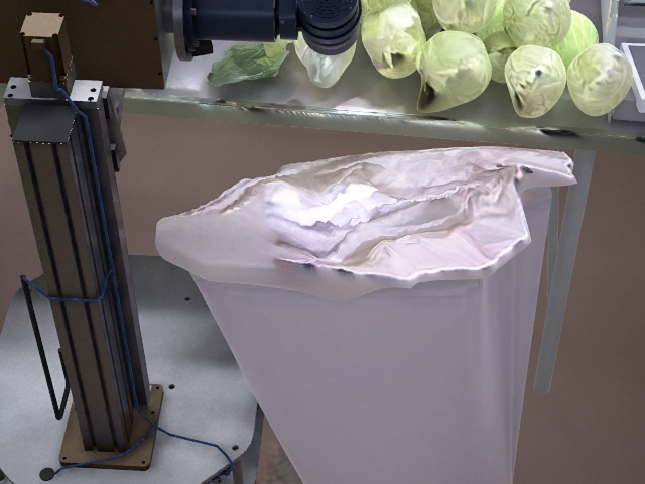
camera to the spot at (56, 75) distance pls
The scene depth at the spot at (56, 75) is 6.4 feet.

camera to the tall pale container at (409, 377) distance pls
The scene depth at the tall pale container at (409, 377) is 7.7 feet.

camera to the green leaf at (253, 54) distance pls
The scene depth at the green leaf at (253, 54) is 8.4 feet.

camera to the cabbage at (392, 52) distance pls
The scene depth at the cabbage at (392, 52) is 8.0 feet.

